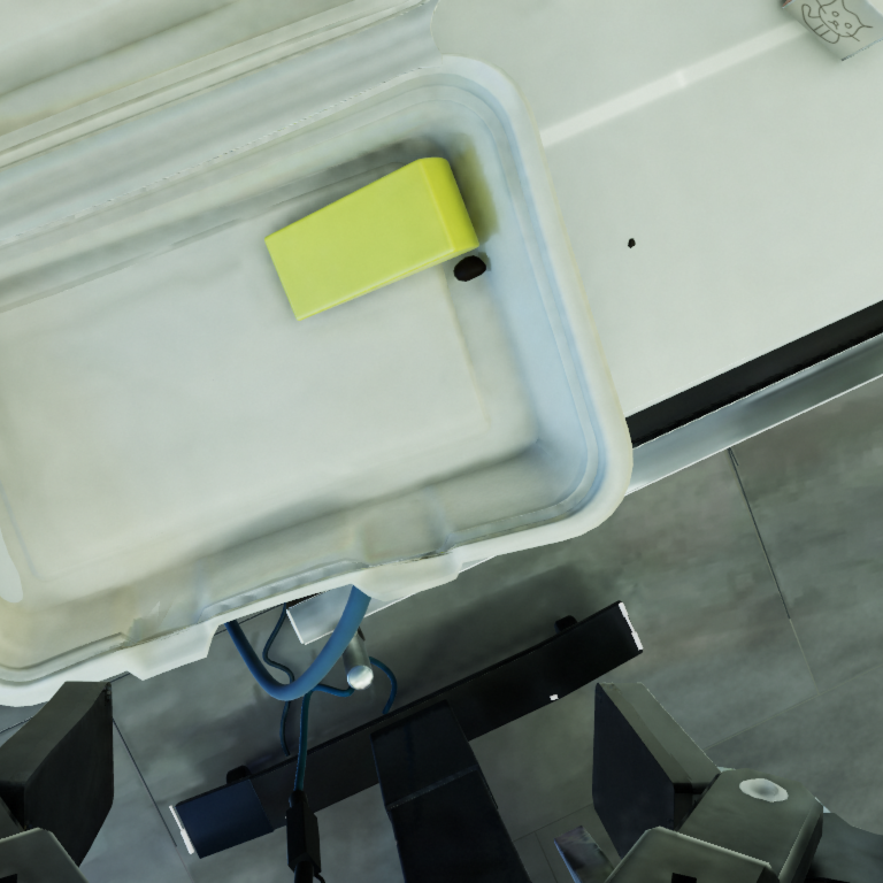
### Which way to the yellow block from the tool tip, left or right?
Looks like right.

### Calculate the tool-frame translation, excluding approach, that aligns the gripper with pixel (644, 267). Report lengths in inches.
The move is 4.0 inches to the right and 3.8 inches up.

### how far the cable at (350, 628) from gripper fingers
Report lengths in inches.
It's 7.5 inches.

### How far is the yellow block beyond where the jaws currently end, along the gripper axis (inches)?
Around 4.5 inches forward.

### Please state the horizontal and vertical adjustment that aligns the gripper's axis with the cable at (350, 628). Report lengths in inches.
In the tool frame, pointing the fingers straight at the cable at (350, 628) calls for a shift of 0.2 inches to the left and 1.7 inches down.

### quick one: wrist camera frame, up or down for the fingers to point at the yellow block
Direction: up.

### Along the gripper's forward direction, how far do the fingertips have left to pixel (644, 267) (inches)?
Estimated 6.8 inches.

